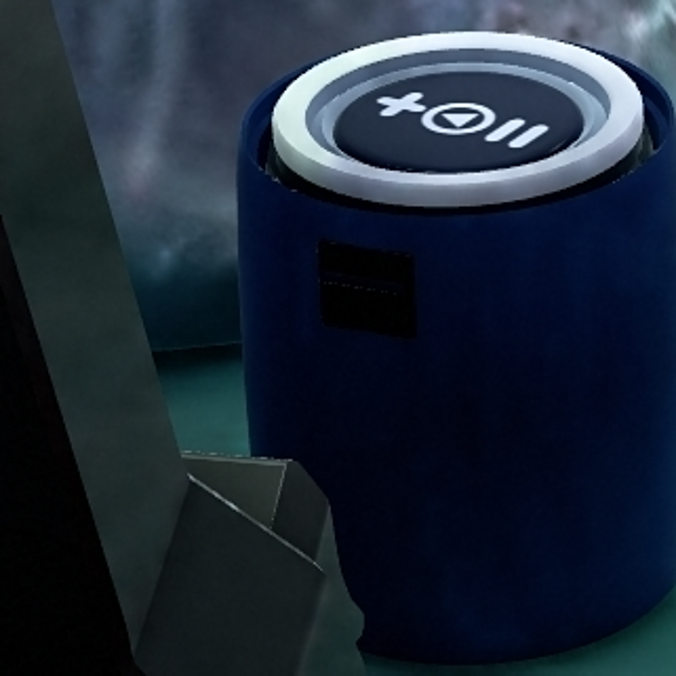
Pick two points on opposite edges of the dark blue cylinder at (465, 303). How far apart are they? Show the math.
Physical span ≈ 12.4 cm
Edges: (453, 33), (483, 665)
Span in the image = √((483 − 453)² + (665 − 33)²) = 633 px
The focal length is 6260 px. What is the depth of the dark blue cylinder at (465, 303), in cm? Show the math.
Distance from the camera = focal length × physical span ÷ span in the image = 6260 × 12.4 ÷ 633 = 122.6 cm
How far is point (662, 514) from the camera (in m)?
1.210
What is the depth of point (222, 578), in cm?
91.8
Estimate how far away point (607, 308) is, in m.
1.179
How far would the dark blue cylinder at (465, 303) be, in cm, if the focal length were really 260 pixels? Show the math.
Distance from the camera = focal length × physical span ÷ span in the image = 260 × 12.4 ÷ 633 = 5.1 cm
